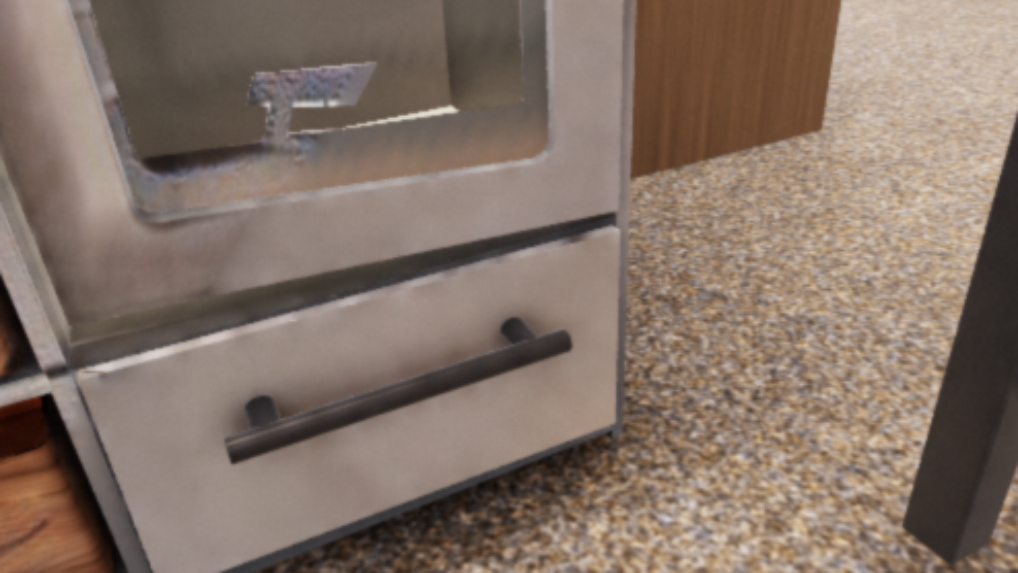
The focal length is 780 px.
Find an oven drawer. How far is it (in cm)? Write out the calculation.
Pixel: (285, 407)
Opposite edges: (117, 482), (617, 346)
Size in the image = √((617 - 117)² + (482 - 346)²) = 518 px
Actual size ≈ 31.2 cm
Distance from the camera = focal length × actual size / size in the image = 780 × 31.2 / 518 = 47.0 cm
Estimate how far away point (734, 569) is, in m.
0.47
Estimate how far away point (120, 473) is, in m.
0.41
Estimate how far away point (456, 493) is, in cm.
54.1
